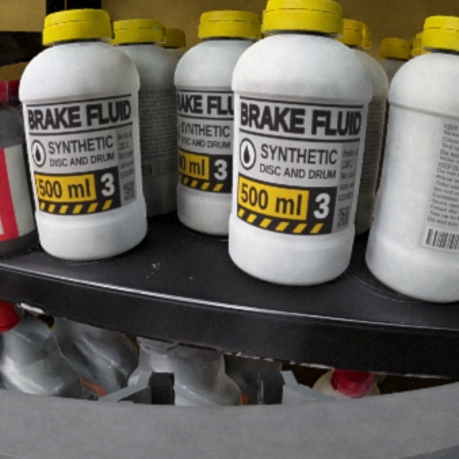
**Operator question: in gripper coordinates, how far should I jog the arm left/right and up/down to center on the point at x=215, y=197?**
0.001 m to the right; 0.088 m up

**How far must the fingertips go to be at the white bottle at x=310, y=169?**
around 0.111 m

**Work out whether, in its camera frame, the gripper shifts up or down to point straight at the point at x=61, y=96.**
up

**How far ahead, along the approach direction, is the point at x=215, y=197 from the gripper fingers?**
around 0.097 m

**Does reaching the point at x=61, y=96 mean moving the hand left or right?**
left

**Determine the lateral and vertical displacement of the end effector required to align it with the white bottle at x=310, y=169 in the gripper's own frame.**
0.046 m to the right; 0.099 m up

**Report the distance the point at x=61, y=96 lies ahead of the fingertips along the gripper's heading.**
around 0.032 m

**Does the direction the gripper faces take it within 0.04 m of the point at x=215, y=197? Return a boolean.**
false

